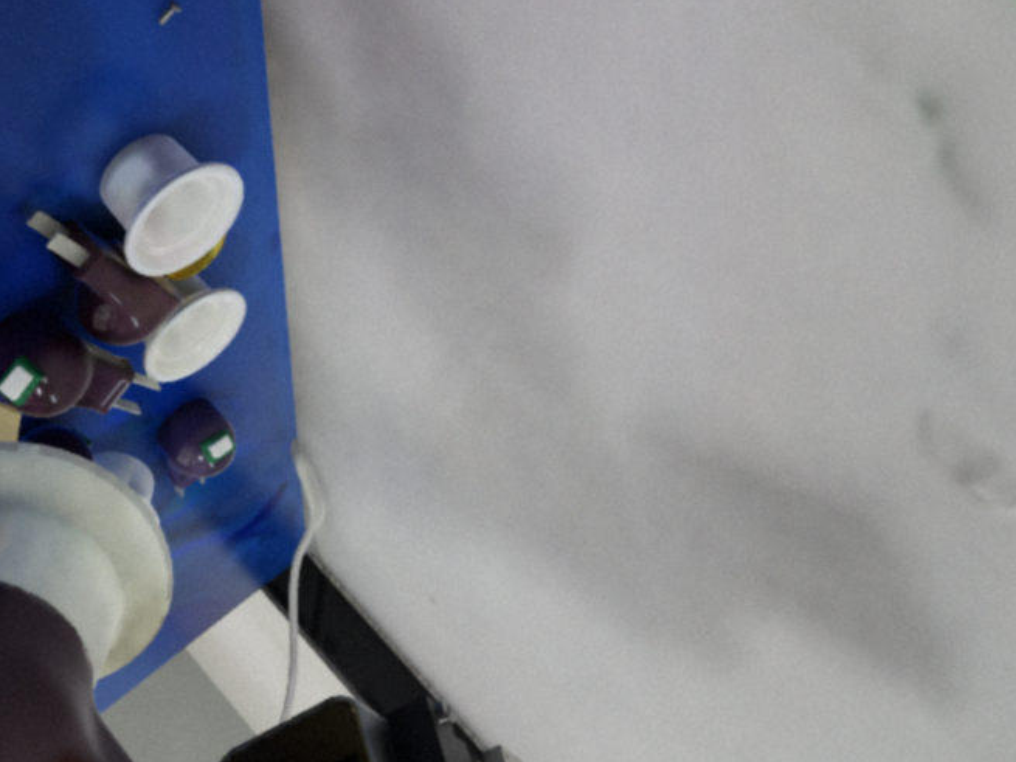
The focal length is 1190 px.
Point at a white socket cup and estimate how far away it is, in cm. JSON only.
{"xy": [193, 194], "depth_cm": 42.5}
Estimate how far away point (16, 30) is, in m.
0.333
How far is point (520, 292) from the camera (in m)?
0.387
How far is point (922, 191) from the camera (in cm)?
23.3
